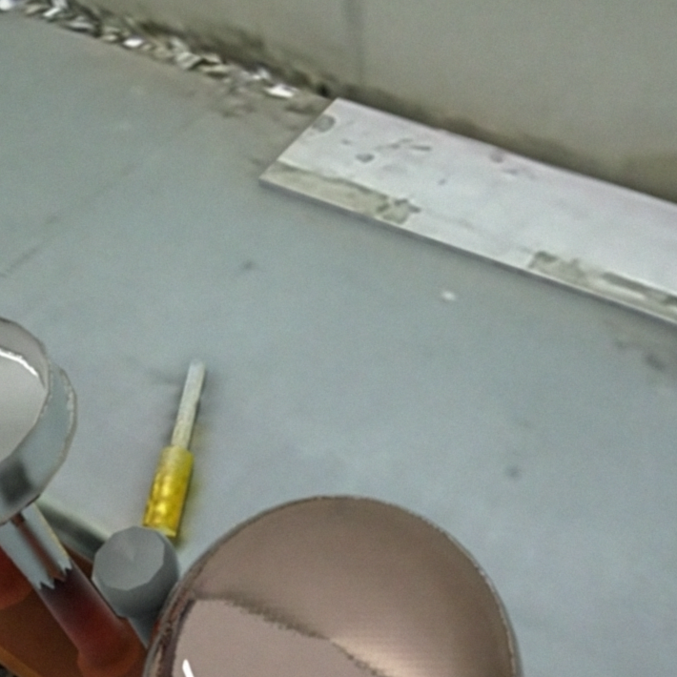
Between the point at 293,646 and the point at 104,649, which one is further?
the point at 104,649

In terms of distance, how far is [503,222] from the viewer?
46.5cm

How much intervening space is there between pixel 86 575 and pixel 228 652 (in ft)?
0.743

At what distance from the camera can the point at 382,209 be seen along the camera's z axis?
476 millimetres

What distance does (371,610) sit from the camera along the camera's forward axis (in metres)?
0.101

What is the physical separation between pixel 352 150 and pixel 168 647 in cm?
44.5

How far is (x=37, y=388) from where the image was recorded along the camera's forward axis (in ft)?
0.592

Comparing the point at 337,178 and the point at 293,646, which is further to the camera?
the point at 337,178

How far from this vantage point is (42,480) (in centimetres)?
16.7

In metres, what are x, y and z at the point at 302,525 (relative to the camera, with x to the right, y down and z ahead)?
(-0.005, 0.026, 0.110)

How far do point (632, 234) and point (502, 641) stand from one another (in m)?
0.399

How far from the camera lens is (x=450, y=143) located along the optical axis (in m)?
0.517

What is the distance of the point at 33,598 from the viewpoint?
296 millimetres

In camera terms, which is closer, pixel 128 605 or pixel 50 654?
pixel 128 605

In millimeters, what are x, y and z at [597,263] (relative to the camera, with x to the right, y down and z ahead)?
(149, -43, 441)

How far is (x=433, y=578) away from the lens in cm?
10.5

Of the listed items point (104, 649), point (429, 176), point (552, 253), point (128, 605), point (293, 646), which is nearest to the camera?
point (293, 646)

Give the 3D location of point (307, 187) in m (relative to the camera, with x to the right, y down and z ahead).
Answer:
(-0.019, -0.095, 0.491)

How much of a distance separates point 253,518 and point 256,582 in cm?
1.2

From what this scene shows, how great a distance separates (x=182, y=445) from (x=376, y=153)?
0.246 metres

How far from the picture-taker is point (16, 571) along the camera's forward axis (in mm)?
291

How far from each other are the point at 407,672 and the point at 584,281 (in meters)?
0.368

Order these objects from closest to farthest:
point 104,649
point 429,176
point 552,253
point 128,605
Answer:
point 128,605 → point 104,649 → point 552,253 → point 429,176
